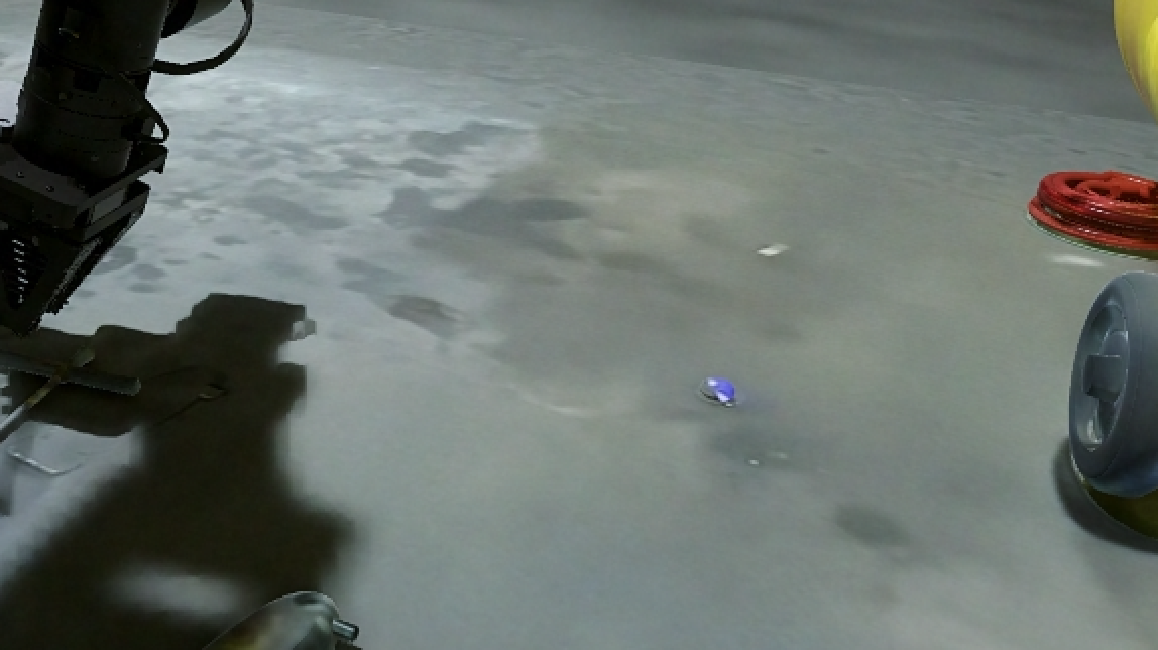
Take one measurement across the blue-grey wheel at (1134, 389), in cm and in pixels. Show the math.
True size ≈ 11.0 cm
Endpoints: (1119, 496), (1151, 272)
Apparent size = √((1151 - 1119)² + (496 - 272)²) = 226 px
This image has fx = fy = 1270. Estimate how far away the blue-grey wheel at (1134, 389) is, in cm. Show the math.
Depth = focal length × true size / apparent size = 1270 × 11.0 / 226 = 61.8 cm
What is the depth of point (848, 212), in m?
1.022
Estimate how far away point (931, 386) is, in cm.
74.3
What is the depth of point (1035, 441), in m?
0.692
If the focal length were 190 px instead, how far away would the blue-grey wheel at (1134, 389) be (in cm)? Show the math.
Depth = focal length × true size / apparent size = 190 × 11.0 / 226 = 9.2 cm
